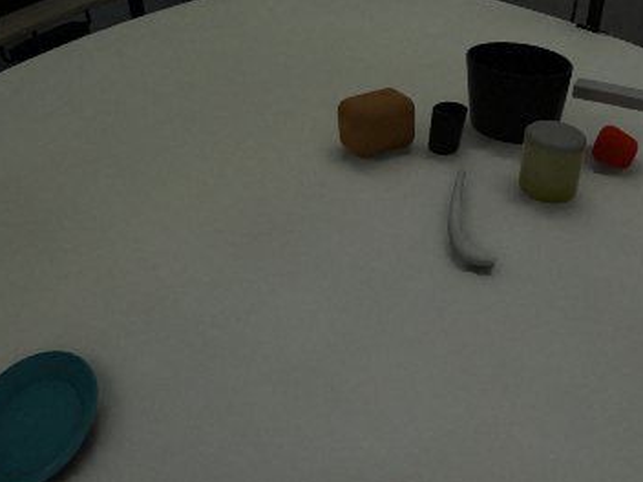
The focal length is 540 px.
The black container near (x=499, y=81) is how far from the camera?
0.422 m
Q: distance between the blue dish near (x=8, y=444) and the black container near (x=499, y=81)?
0.438 m
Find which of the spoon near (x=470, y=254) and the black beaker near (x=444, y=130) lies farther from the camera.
the black beaker
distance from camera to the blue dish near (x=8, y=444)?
0.264 m
